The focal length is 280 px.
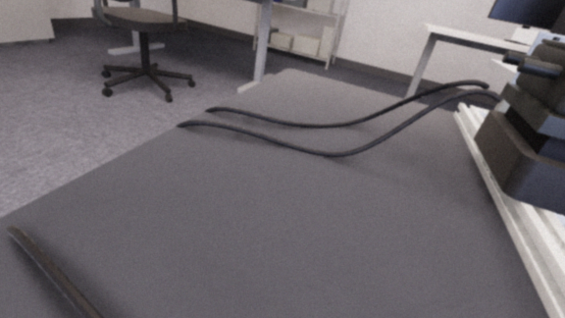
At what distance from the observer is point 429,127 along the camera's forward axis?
336mm

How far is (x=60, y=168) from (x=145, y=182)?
1334mm

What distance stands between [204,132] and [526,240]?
0.236 m

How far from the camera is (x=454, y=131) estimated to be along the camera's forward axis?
0.340 meters

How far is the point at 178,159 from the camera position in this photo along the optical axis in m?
0.196

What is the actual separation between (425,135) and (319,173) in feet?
0.549

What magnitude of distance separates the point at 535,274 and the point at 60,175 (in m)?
1.452

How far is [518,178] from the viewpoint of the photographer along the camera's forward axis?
18.2cm

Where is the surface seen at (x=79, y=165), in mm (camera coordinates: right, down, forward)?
(-867, 27, 1243)

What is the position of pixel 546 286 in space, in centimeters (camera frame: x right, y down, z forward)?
(13.5, 6.5, 14.2)

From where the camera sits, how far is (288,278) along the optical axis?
13.1 cm

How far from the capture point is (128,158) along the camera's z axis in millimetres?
188

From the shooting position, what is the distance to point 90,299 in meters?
0.110

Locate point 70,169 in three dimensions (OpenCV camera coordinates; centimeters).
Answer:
(-88.5, 4.3, 121.1)

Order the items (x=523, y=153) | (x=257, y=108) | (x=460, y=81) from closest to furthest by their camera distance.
1. (x=523, y=153)
2. (x=460, y=81)
3. (x=257, y=108)

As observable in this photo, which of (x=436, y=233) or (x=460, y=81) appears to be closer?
(x=436, y=233)

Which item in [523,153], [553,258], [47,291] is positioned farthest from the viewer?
[523,153]

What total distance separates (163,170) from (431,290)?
0.166 meters

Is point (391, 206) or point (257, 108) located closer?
point (391, 206)

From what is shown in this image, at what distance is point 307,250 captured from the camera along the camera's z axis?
14.6 centimetres

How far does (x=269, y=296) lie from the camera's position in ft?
0.399

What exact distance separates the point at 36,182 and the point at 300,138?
1.297 m

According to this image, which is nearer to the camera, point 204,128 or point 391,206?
point 391,206
